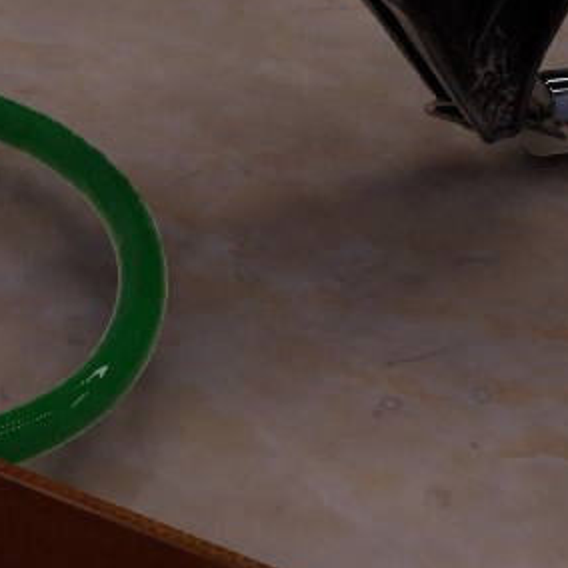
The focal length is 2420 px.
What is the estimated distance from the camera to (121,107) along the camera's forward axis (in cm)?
71.9

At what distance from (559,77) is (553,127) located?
0.02 meters

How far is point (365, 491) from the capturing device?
1.819 feet

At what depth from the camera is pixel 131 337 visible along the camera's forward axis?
55.6 centimetres

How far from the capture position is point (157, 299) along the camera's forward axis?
0.57 m

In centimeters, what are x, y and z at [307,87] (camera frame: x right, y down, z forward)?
(0.7, -6.1, 74.4)

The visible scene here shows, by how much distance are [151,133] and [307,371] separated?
13.4cm

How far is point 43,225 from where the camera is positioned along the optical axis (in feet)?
2.13

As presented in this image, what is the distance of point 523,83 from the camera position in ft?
2.25

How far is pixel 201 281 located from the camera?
0.63m

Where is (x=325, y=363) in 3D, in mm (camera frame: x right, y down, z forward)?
(10, 20, 602)

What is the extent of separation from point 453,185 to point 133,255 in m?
0.14

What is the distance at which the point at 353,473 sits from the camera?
56.0cm

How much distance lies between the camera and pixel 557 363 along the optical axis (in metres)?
0.61

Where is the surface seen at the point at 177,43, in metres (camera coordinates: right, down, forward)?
(-0.034, -0.076, 0.763)

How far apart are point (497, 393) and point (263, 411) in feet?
0.20
